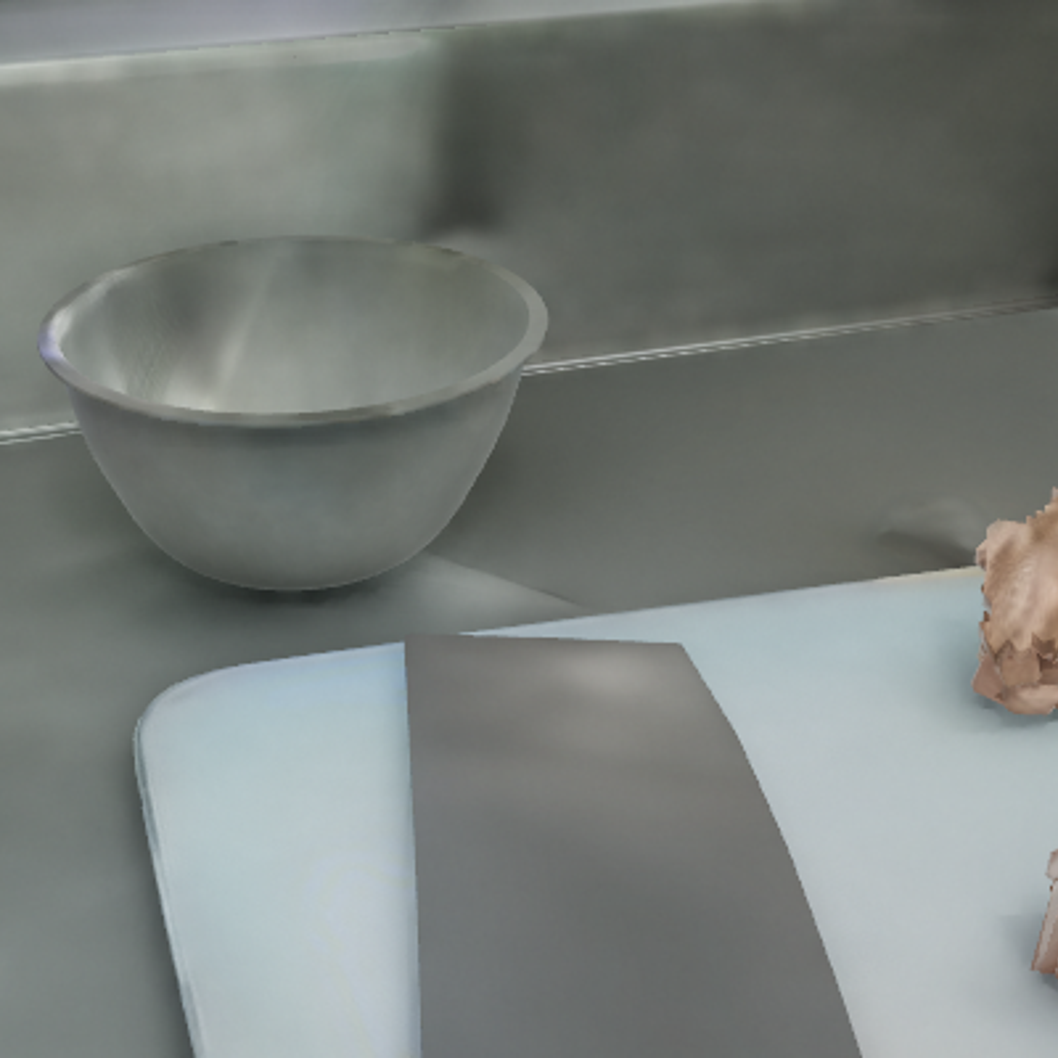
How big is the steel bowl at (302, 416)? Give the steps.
Physical size ≈ 13.5 cm
Edges: (74, 412), (507, 412)
Size in the image = 507 - 74 = 433 px
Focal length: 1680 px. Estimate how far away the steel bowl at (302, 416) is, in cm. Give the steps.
Distance = focal length × physical size / size in the image = 1680 × 13.5 / 433 = 52.4 cm
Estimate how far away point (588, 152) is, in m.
0.684
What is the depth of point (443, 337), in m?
0.611
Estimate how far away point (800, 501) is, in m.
0.600
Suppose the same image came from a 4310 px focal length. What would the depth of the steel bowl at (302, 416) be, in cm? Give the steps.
Distance = focal length × physical size / size in the image = 4310 × 13.5 / 433 = 134.4 cm
